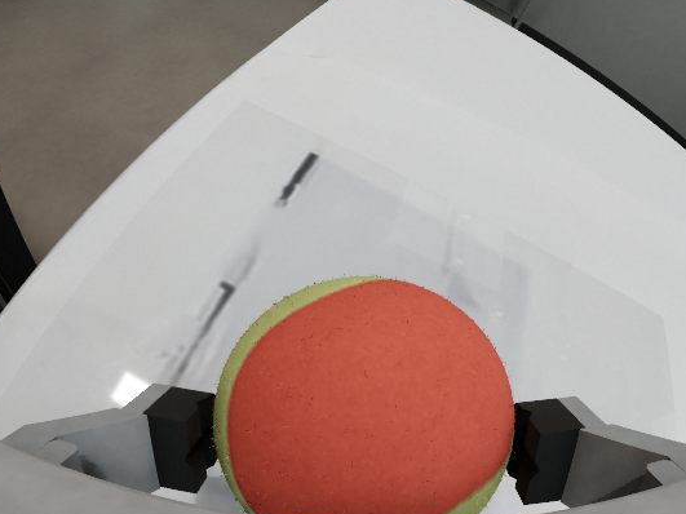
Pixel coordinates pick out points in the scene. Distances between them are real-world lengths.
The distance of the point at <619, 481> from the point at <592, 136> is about 18 in.
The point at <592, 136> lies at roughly 16 in from the camera.
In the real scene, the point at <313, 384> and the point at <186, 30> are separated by 74 in, point to point.
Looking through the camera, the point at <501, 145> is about 12 in away.
